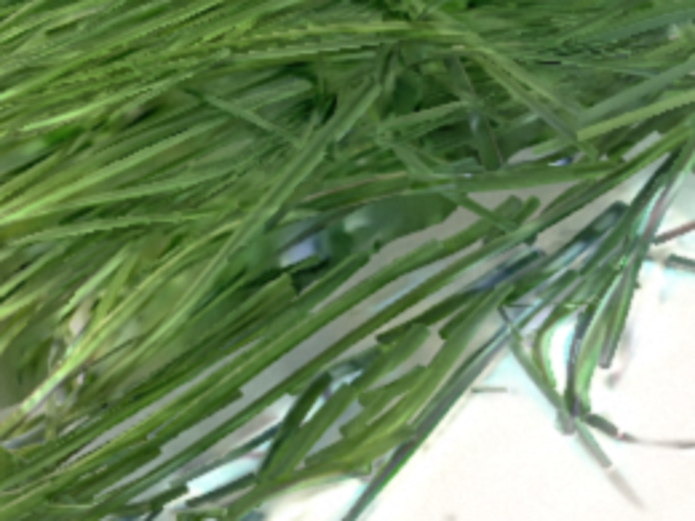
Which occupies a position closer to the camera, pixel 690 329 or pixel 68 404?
pixel 68 404

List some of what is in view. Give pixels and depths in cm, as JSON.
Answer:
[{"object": "long green leaf", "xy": [311, 367], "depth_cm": 70.6}]

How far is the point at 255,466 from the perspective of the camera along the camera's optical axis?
702 mm

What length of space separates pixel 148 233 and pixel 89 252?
2.4 centimetres

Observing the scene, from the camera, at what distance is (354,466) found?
701 millimetres

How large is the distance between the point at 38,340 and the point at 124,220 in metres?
0.06

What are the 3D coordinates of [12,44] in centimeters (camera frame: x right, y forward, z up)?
(-13.6, 72.7, 8.8)

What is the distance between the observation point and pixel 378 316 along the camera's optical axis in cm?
72.5

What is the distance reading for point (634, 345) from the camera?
74.2 cm

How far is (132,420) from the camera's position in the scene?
0.71 m

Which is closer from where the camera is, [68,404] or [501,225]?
[68,404]

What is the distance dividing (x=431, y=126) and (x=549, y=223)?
65 millimetres

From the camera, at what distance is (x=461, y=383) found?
0.73 metres

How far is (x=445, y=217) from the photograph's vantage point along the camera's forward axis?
77.2cm

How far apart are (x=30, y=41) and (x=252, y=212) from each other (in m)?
0.12

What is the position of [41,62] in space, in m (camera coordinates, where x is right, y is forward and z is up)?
(-0.124, 0.722, 0.080)

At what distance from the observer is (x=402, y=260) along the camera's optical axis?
2.447ft
